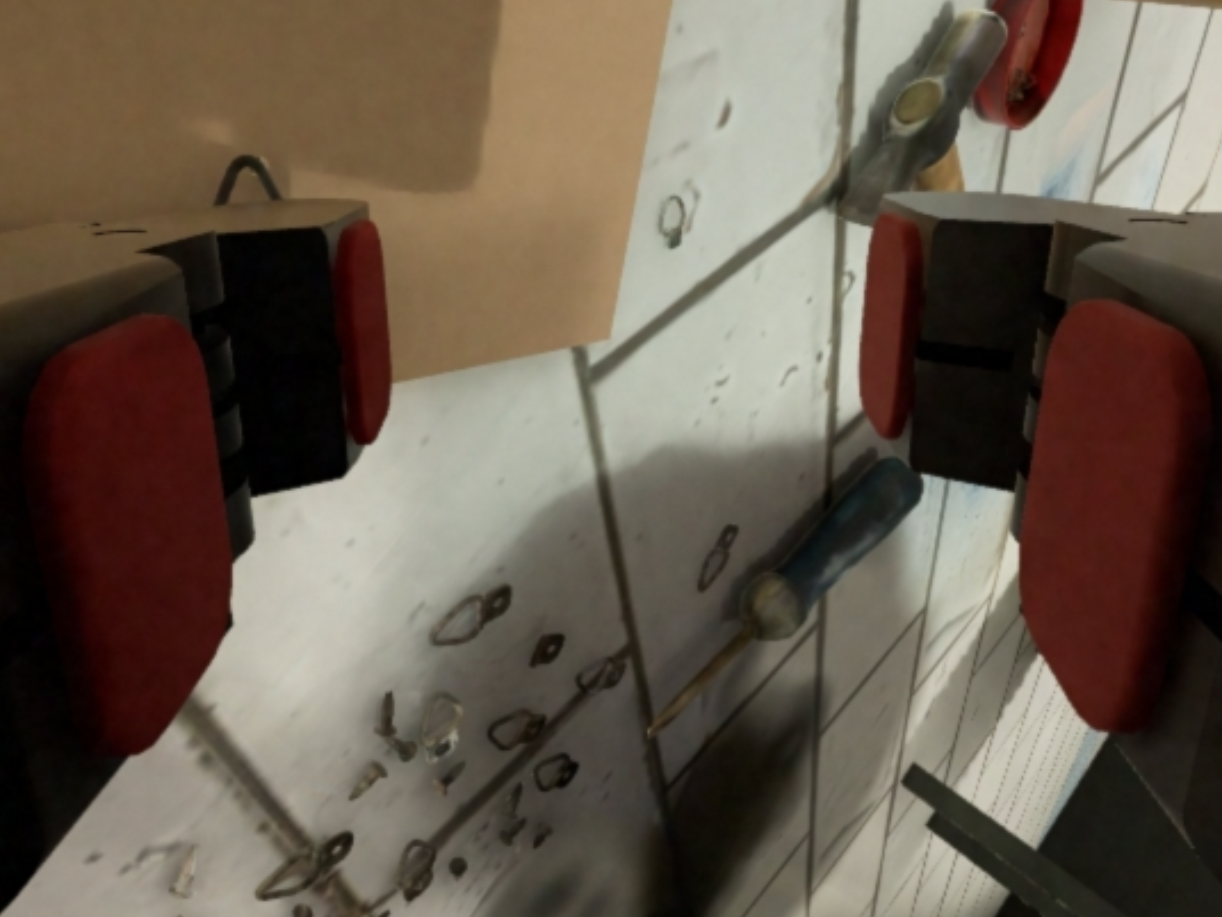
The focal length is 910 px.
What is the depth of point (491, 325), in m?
0.23
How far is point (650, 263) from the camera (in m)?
0.27
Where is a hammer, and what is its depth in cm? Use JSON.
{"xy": [926, 133], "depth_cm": 31.2}
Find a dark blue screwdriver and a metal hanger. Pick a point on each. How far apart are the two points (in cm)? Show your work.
Dark blue screwdriver: at (885, 482), depth ≈ 42.9 cm
Metal hanger: at (327, 856), depth ≈ 26.7 cm
Difference across the image ≈ 24.0 cm
Depth difference = 42.9 - 26.7 = 16.2 cm
Distance = √(difference across the image² + depth difference²) = √(24.0² + 16.2²) = 29.0 cm
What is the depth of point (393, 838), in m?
0.29
